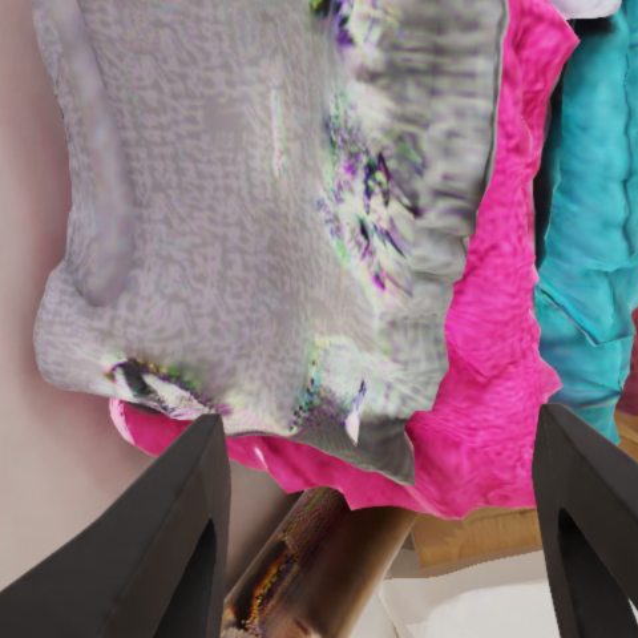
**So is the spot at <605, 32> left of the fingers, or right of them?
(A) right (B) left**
A

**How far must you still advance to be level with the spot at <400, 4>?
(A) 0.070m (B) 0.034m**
A

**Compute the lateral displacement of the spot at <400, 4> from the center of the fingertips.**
0.006m to the right

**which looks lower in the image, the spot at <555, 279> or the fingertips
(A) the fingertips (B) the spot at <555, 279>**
A

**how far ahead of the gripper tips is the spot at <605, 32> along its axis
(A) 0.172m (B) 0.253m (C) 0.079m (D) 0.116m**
D

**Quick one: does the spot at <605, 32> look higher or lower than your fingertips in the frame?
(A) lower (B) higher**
B

